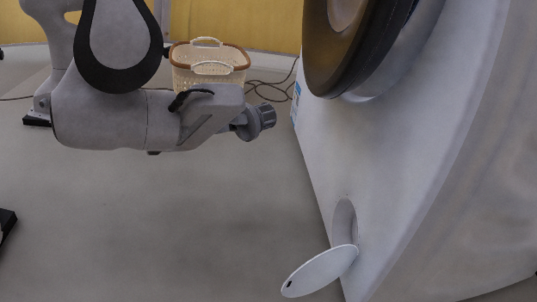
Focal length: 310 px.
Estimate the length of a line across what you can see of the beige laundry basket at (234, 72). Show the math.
Physical span ≈ 22.3 cm
Edge pixels: (172, 67), (250, 59)
Apparent span = √((250 - 172)² + (67 - 59)²) = 78 px
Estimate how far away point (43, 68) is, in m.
1.088
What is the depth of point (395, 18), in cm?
24.0
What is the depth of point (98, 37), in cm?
26.4
